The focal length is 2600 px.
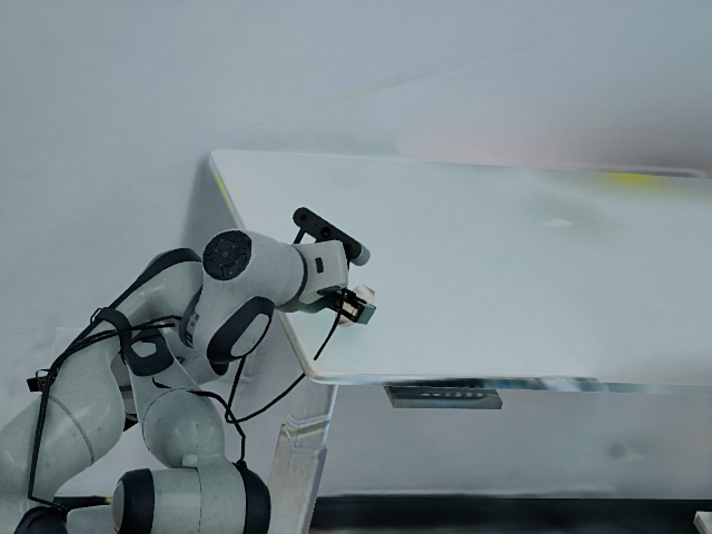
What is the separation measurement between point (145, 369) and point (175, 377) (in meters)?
0.045

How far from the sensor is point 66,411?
128.42 inches

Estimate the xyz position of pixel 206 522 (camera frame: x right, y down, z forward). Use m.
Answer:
(-0.200, 0.342, 3.473)

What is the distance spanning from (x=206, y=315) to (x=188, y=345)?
72 mm

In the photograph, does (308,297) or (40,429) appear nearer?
(40,429)

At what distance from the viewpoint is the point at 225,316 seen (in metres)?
3.364

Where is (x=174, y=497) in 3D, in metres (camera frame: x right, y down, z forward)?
(-0.243, 0.308, 3.463)

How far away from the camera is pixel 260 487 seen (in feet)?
11.532

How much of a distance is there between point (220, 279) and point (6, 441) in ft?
1.130

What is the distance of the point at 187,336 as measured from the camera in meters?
3.399

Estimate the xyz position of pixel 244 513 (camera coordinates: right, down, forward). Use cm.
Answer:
(-15.0, 33.1, 349.1)

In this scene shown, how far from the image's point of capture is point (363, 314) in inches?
139.64

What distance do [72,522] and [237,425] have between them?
1.202 feet

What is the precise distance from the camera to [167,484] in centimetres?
347.2

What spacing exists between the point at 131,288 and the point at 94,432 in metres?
0.238

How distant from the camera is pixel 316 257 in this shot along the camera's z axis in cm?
345.0

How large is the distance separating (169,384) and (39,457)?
1.390 feet

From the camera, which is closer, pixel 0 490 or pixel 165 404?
pixel 0 490

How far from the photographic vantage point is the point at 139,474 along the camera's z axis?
3478 mm

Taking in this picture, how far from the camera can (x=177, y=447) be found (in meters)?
3.519

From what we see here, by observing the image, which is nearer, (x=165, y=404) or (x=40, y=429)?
(x=40, y=429)
